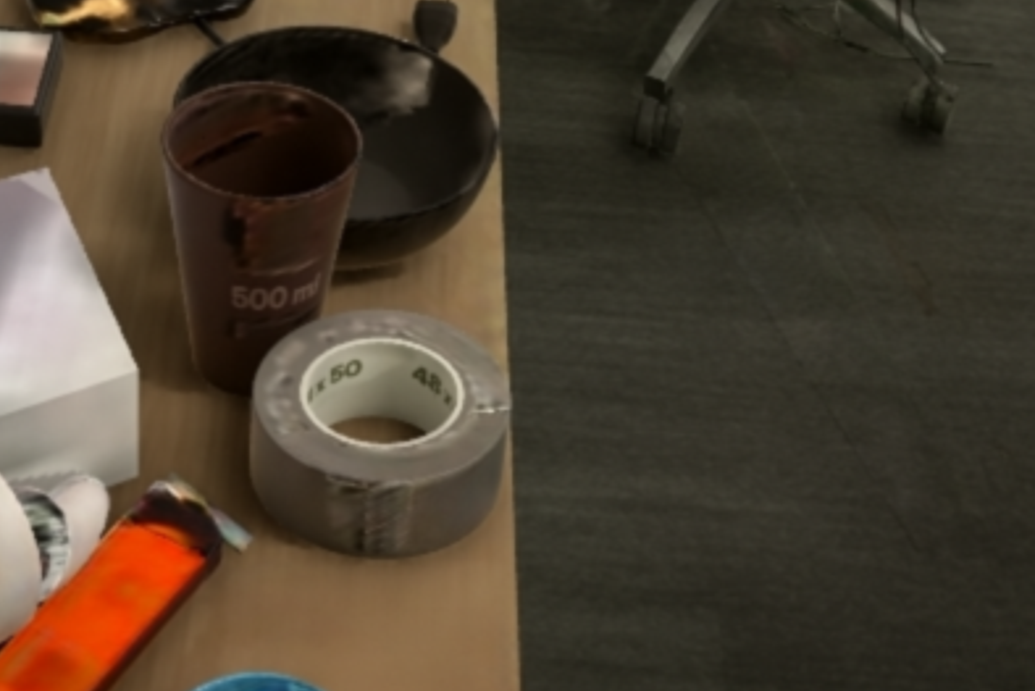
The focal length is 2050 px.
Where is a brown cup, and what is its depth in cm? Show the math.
Pixel: (240, 214)
Endpoints: (252, 81), (289, 333)
Apparent size = sqrt((289 - 252)**2 + (333 - 81)**2) = 255 px
True size ~ 11.9 cm
Distance from the camera = focal length * true size / apparent size = 2050 * 11.9 / 255 = 95.7 cm
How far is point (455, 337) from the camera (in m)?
0.958
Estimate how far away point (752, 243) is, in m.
2.280
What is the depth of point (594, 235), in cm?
226.9
